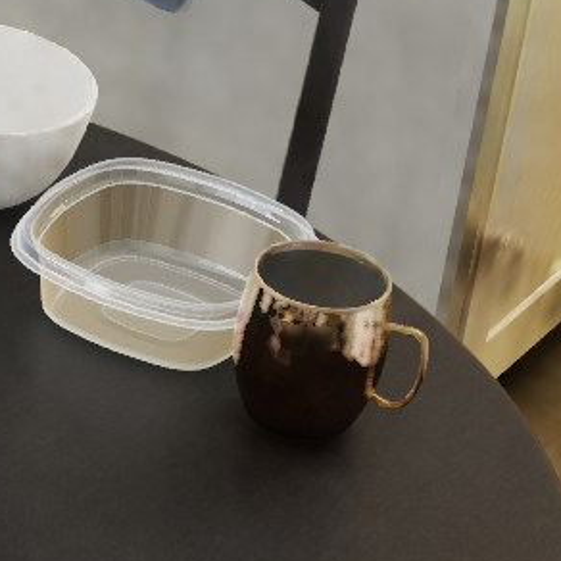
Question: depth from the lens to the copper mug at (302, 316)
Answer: about 279 cm

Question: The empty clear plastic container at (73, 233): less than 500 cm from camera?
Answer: yes

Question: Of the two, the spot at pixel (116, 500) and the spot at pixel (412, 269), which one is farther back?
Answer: the spot at pixel (412, 269)

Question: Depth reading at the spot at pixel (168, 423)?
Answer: about 284 cm

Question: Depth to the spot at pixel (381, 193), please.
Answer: about 400 cm

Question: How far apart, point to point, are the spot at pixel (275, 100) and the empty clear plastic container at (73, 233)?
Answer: about 106 cm

